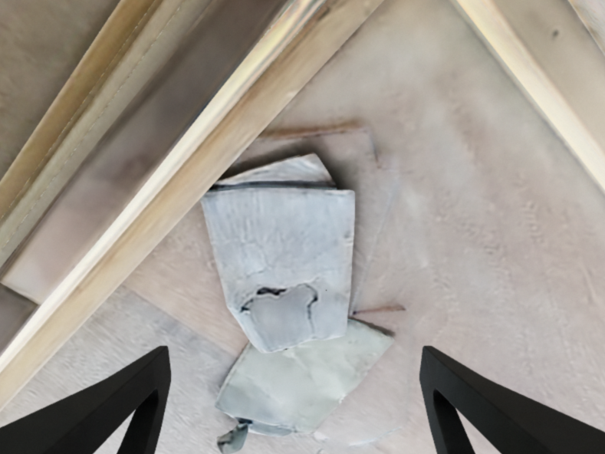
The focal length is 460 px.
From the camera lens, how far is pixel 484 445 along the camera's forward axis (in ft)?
1.071

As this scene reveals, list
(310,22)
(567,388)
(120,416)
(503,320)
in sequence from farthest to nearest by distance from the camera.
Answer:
(567,388) > (503,320) > (310,22) > (120,416)

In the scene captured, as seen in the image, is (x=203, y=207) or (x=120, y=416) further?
(x=203, y=207)

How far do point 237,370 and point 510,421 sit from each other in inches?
8.00

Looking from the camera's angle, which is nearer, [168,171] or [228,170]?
[168,171]

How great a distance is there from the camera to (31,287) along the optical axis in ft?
0.471

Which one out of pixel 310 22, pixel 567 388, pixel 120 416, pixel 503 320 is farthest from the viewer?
pixel 567 388

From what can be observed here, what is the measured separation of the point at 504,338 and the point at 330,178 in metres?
0.153

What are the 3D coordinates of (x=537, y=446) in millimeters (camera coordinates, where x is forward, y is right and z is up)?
(89, 45, -42)

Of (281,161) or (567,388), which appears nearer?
(281,161)

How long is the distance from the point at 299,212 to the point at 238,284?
55 mm

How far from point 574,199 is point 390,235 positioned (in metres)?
0.090

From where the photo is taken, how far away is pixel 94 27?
7.00 inches

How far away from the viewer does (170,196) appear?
0.199m

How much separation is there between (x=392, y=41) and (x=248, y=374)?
204 mm

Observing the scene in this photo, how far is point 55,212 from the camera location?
0.125m

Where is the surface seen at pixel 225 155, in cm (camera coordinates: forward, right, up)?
(19.0, -3.3, 3.0)

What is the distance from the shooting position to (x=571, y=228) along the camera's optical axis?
0.768 ft

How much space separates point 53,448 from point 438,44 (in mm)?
184

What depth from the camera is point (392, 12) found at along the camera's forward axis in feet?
0.587

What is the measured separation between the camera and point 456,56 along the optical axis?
0.618 feet

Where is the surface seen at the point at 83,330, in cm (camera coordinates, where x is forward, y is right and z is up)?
(26.4, -12.8, -6.0)

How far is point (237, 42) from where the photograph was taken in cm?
12.6
